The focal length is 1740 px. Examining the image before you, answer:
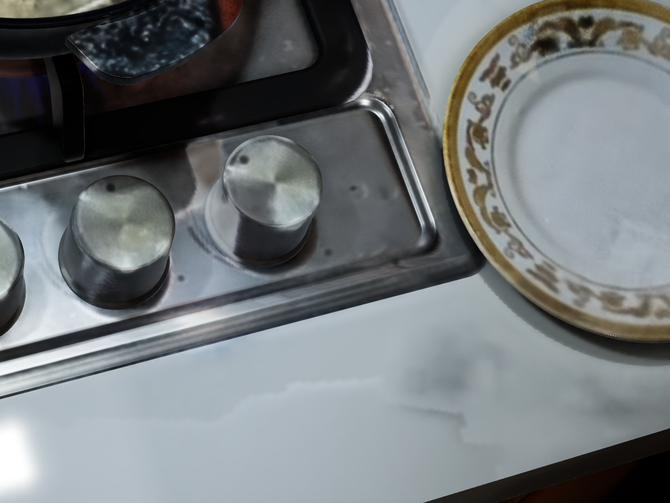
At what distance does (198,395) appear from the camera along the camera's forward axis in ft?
2.145

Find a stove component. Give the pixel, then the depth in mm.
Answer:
(85, 140), 674 mm

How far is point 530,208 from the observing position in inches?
27.86

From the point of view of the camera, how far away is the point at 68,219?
666 millimetres

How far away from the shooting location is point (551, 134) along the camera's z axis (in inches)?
28.49

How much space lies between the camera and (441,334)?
2.245 feet

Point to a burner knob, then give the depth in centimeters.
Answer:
(107, 266), 62.4 centimeters

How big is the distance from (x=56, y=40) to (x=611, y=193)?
0.247m

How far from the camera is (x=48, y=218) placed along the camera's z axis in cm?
66.5

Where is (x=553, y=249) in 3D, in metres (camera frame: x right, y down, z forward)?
(0.088, -0.001, 0.702)

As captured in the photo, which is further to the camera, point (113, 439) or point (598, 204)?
point (598, 204)

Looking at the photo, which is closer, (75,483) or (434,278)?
(75,483)

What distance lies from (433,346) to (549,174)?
9.2 cm

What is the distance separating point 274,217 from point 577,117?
15.6 centimetres

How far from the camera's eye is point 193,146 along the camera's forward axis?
68.9cm

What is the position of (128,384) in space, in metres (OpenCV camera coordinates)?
(-0.077, 0.049, 0.650)

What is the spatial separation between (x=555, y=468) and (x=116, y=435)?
17.5 centimetres

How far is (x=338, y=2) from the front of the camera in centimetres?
72.2
